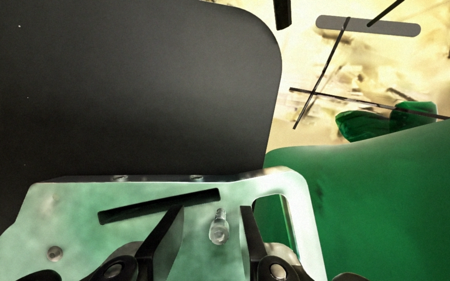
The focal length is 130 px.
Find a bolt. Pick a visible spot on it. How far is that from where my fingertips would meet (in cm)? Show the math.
Where the fingertips would meet: pixel (211, 218), depth: about 8.7 cm
Bolt: pixel (217, 234), depth: about 8.5 cm
Forward = object depth - fingertip depth = 8.5 - 8.7 = -0.2 cm
Right of the fingertips: about 0.4 cm
Down from the fingertips: about 1.0 cm
Straight-line distance = sqrt(forward^2 + right^2 + down^2) = sqrt((-0.2)^2 + 0.4^2 + 1.0^2) = 1.1 cm
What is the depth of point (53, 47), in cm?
12.5
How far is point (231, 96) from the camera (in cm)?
12.3
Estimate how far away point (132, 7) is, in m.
0.123
